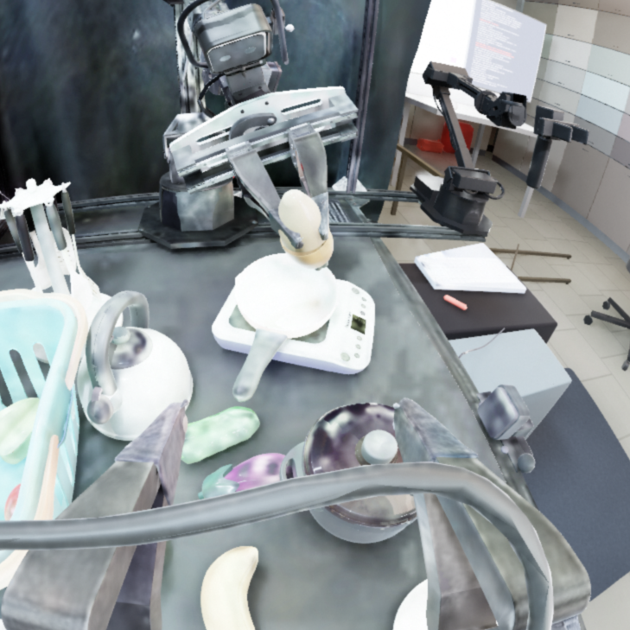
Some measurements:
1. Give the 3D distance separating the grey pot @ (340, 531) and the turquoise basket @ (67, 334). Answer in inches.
10.3
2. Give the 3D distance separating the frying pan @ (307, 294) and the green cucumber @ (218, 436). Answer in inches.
8.2
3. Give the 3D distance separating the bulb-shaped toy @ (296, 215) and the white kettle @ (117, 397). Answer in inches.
8.7
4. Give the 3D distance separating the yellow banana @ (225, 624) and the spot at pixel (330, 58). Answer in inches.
33.7
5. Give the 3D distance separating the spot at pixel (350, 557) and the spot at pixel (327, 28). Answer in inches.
32.5
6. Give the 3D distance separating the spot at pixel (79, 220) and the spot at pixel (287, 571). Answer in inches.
28.3
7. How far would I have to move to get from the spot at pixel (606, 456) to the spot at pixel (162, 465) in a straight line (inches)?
70.5
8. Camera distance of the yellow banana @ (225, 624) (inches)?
8.1
